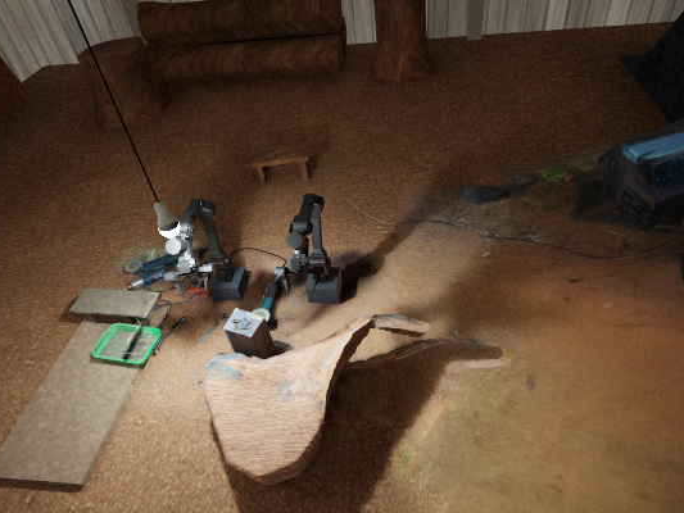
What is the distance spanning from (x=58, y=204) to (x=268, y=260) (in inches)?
63.10

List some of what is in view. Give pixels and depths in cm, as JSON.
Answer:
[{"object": "green shallow plastic container", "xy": [108, 346], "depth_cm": 211.2}, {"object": "dark green angle grinder", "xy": [266, 313], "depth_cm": 210.9}, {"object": "upright rectangular block", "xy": [254, 341], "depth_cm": 185.6}, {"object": "long flat board", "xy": [72, 431], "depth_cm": 182.4}, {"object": "dark boxy machine", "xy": [648, 208], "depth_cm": 216.6}, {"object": "large wooden log", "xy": [263, 409], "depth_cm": 168.5}]

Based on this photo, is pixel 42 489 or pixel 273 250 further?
pixel 273 250

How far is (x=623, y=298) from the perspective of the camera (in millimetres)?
2057

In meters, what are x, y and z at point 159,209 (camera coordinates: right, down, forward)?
(-0.555, -0.143, 1.456)

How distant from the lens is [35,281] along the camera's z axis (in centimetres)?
254.0

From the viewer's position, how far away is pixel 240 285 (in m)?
2.243

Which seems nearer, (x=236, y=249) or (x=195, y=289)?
(x=195, y=289)

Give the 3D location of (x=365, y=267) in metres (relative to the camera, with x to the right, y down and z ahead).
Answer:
(0.113, 0.053, 2.364)

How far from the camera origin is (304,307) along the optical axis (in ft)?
7.254

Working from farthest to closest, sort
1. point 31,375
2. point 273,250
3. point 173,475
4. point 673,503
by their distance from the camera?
point 273,250 → point 31,375 → point 173,475 → point 673,503

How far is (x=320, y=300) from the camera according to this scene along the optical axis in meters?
2.203

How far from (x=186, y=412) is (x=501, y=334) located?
4.234 ft

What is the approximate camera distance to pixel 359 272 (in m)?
2.345

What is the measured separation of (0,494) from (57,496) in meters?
0.220

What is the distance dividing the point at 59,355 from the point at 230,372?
930 millimetres

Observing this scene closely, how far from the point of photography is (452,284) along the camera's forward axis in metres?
2.200

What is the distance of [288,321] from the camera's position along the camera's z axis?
7.105 feet
